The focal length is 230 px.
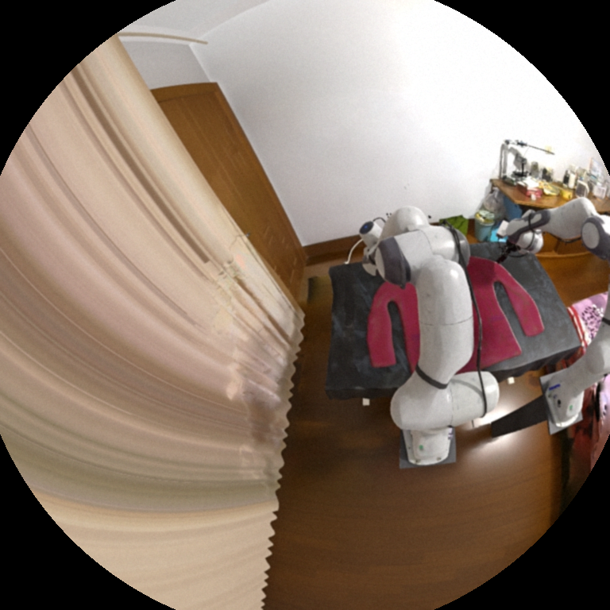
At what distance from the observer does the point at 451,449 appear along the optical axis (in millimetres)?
546

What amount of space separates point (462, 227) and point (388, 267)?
2172mm

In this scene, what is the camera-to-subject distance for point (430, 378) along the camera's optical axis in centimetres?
36.4

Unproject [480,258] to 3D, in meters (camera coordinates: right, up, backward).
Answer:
(0.925, 0.244, -0.934)

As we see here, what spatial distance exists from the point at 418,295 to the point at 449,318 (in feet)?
0.26

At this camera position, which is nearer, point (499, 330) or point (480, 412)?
point (480, 412)

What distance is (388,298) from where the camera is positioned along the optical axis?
102.0 cm

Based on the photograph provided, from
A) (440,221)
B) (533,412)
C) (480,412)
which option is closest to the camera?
(480,412)

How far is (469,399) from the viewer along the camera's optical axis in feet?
1.12

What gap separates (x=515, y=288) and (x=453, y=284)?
872mm

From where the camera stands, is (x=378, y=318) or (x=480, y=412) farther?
(x=378, y=318)

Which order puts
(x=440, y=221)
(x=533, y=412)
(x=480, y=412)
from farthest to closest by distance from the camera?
(x=440, y=221) → (x=533, y=412) → (x=480, y=412)

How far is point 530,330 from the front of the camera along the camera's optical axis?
0.63 metres

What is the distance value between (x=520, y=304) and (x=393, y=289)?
649 mm

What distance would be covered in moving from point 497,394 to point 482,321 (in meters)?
0.57

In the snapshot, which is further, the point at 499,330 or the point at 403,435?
the point at 499,330

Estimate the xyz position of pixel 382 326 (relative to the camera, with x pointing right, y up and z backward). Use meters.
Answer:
(0.334, -0.094, -0.944)

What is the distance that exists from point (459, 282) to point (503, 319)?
0.72 meters

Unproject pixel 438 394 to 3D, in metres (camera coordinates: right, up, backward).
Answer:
(0.250, -0.168, -0.355)

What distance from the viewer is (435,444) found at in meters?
0.52

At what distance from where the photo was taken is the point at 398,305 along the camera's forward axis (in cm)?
97.8

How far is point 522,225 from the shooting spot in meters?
0.53

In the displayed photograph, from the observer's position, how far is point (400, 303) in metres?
0.98
